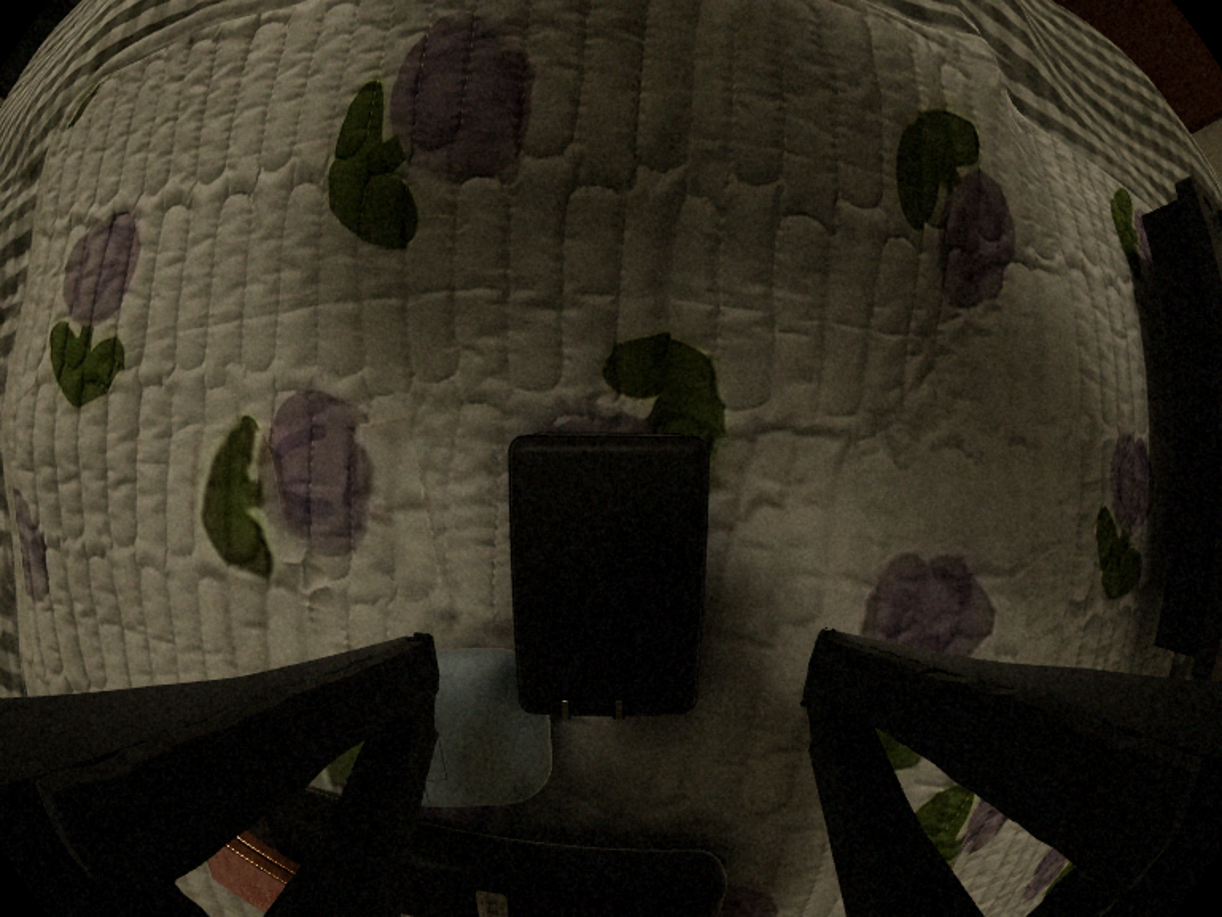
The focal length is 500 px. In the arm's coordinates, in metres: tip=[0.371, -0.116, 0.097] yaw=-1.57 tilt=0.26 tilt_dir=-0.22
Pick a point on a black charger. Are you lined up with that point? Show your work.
Black charger: at (635, 573)
Spot straight below the gripper: (610, 620)
Error right in the image ≈ 0.005 m
Error up in the image ≈ 0.011 m
Image right, in the arm's axes = (cos(yaw), sin(yaw)) = (cos(-1.57), sin(-1.57)) = (0.001, -1.000)
Image up, in the arm's axes = (-sin(yaw), cos(yaw)) = (1.000, 0.001)
Move = error right × image right + error up × image up = 0.005 × (0.001, -1.000) + 0.011 × (1.000, 0.001) = (0.011, -0.005) m
Target = tip + move = (0.371, -0.116) + (0.011, -0.005) = (0.382, -0.121) m
Length of the move = √(0.011² + (-0.005)²) = 0.012 m
Lined up (within 0.02 m)? 0.012 < 0.02, so yes
